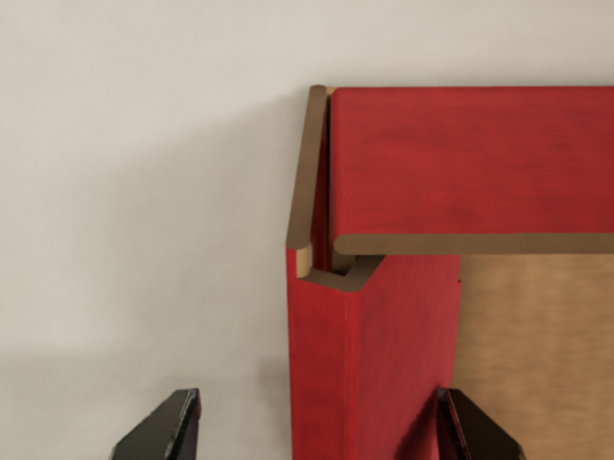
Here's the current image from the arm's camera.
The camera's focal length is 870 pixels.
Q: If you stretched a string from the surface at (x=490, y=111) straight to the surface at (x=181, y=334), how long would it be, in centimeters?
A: 6.9 centimeters
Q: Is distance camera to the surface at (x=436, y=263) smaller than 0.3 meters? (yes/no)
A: yes
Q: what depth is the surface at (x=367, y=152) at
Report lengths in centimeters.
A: 10.7 centimeters
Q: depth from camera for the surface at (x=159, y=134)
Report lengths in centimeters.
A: 13.5 centimeters
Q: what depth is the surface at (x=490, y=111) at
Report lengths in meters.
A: 0.119 meters
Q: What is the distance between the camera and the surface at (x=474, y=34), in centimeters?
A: 12.6 centimeters
